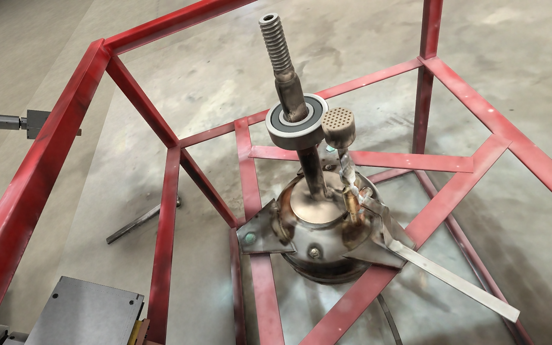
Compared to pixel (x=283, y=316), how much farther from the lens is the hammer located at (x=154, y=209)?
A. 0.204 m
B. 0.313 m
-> B
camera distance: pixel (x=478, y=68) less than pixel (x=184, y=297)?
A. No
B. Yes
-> A
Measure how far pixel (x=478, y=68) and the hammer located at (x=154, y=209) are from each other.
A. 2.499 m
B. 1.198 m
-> B
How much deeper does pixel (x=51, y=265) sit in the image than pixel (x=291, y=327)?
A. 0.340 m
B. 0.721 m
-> A
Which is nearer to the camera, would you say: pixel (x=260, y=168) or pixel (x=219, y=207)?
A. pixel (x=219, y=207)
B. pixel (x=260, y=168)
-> A
